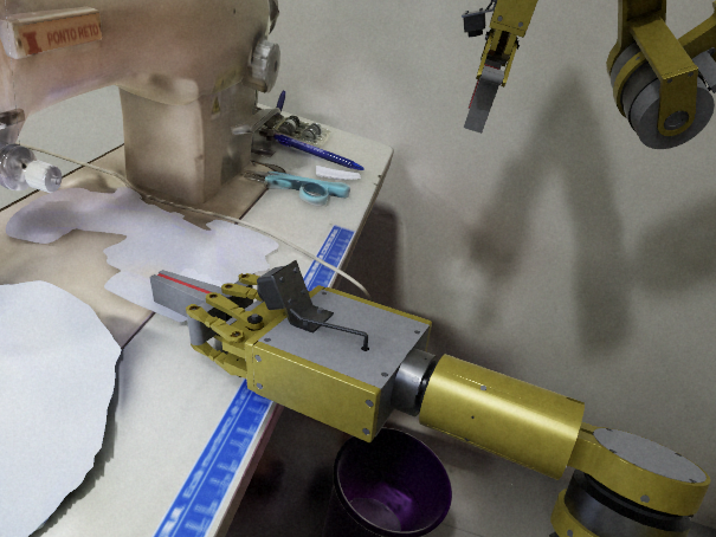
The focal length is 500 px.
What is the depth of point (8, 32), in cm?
25.3
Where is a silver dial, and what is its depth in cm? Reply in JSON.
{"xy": [264, 53], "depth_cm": 53.6}
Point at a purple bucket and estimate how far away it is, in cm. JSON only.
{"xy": [379, 465], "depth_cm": 113.2}
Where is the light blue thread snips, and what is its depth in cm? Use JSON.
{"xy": [336, 187], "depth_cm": 64.1}
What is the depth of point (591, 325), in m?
1.134
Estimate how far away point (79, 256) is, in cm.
43.7
